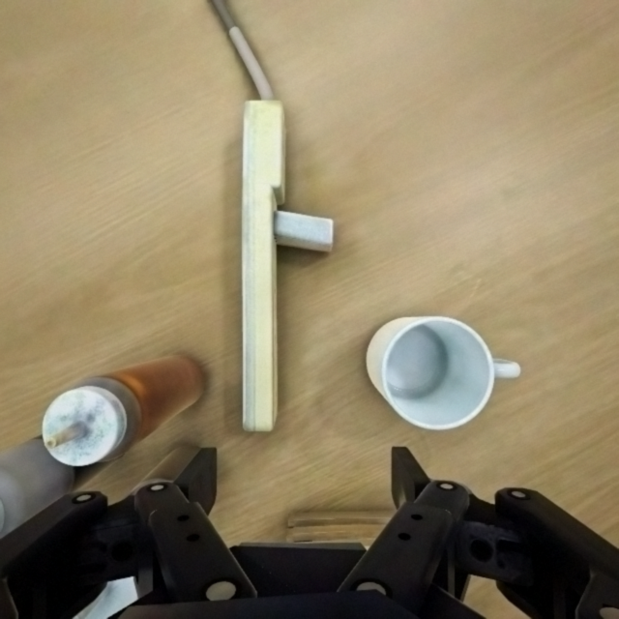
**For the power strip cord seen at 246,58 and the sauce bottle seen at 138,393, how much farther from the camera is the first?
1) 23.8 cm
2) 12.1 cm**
2

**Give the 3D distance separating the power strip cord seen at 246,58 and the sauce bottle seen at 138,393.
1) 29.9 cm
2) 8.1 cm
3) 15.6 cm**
1

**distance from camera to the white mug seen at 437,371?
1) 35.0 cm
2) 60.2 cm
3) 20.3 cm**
1

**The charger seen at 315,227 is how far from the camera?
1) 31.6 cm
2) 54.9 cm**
1

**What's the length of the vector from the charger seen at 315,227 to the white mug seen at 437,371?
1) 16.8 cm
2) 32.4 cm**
1

